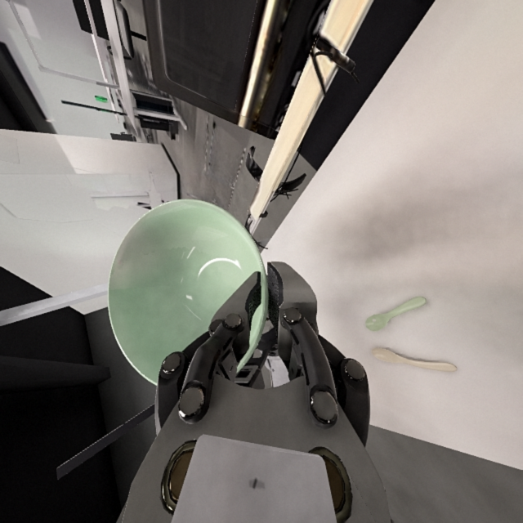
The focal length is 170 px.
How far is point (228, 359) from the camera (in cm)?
7.6
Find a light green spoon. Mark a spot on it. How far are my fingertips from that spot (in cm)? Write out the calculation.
Where the fingertips would meet: at (265, 273), depth ≈ 13.3 cm
Light green spoon: at (414, 301), depth ≈ 35.6 cm
Forward = object depth - fingertip depth = 35.6 - 13.3 = 22.3 cm
Right of the fingertips ≈ 32.6 cm
Down from the fingertips ≈ 7.6 cm
Total distance = sqrt(forward^2 + right^2 + down^2) = sqrt(22.3^2 + 32.6^2 + 7.6^2) = 40.2 cm
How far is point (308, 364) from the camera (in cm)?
6.2
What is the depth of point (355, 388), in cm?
6.7
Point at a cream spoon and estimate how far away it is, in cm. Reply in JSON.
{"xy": [444, 366], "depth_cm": 34.7}
